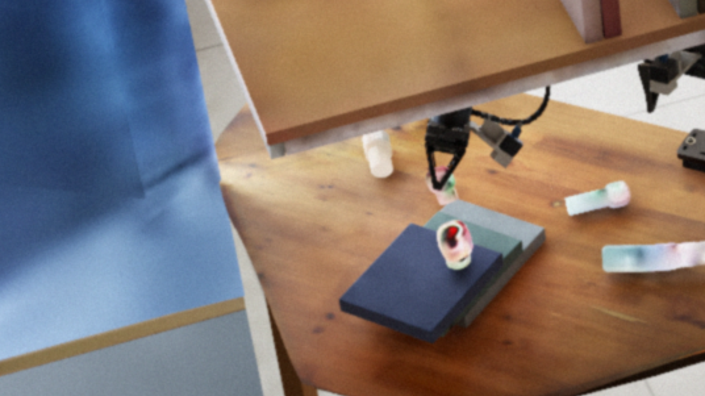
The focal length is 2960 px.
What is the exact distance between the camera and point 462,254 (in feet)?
14.581

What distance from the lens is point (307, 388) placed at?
5.241 metres

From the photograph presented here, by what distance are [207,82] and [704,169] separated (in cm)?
185.1

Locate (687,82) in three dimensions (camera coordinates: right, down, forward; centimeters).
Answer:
(69.0, -23.8, 609.4)

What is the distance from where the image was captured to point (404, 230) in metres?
4.555

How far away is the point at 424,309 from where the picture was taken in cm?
440.7

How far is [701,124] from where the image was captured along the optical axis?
5.980 metres

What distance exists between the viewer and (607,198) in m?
4.632

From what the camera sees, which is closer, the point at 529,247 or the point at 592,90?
the point at 529,247

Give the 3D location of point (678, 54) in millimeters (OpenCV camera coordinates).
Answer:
(464, -205, 4220)

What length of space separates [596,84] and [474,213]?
153.6 cm

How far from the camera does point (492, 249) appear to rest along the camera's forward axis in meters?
4.533

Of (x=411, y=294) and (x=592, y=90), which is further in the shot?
(x=592, y=90)

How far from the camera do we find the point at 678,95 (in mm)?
6063

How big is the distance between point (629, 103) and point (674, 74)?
73.81 inches

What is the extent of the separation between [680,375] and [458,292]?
3.606 ft
